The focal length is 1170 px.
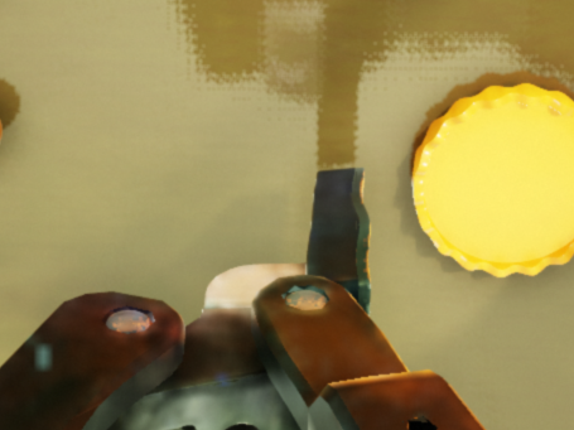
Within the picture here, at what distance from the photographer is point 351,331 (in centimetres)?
11.8

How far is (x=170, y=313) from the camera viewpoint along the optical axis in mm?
121

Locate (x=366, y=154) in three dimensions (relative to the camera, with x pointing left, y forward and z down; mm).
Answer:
(-13, 187, -10)

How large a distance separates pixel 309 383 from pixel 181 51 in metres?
0.085

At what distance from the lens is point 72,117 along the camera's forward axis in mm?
187

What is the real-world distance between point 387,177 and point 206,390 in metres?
0.078

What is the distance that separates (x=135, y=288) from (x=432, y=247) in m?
0.051

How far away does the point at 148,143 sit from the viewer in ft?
0.617

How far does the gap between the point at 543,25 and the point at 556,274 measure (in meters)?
0.044

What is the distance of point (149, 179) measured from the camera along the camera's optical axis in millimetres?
191

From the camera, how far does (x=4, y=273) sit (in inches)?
7.90

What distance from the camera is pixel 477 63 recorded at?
179mm

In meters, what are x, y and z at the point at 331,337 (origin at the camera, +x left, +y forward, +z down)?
(-0.004, 0.117, 0.012)

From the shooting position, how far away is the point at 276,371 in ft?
0.375

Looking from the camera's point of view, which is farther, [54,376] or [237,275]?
[237,275]

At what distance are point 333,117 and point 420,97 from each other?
14mm

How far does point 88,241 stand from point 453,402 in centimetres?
10.9

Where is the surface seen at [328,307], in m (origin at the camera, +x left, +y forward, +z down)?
(-0.004, 0.122, 0.010)

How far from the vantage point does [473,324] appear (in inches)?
7.92
